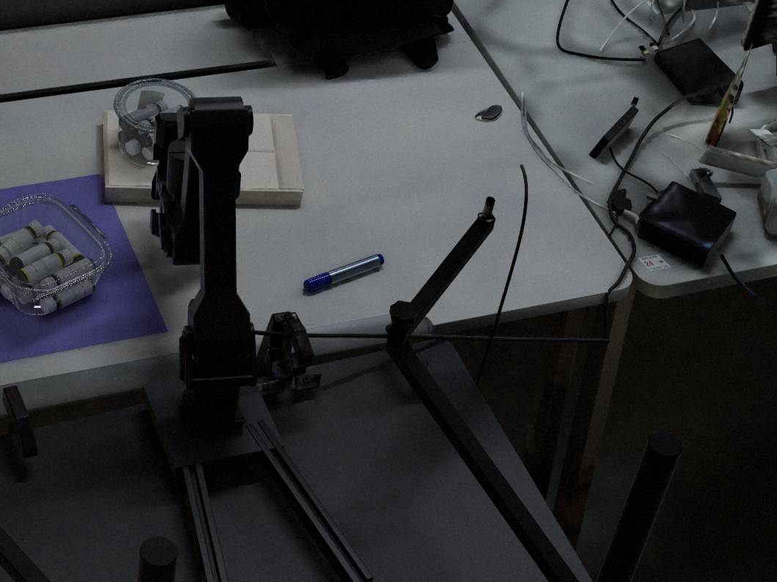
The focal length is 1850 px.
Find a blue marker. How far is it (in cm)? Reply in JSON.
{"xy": [356, 266], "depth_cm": 259.4}
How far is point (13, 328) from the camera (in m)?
2.449
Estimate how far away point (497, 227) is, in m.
2.718
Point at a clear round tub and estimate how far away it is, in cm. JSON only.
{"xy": [139, 153], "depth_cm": 266.3}
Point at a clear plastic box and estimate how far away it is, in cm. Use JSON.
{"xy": [58, 236], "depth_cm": 249.4}
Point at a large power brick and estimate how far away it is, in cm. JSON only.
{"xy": [669, 227], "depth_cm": 270.7}
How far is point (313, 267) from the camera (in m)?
2.607
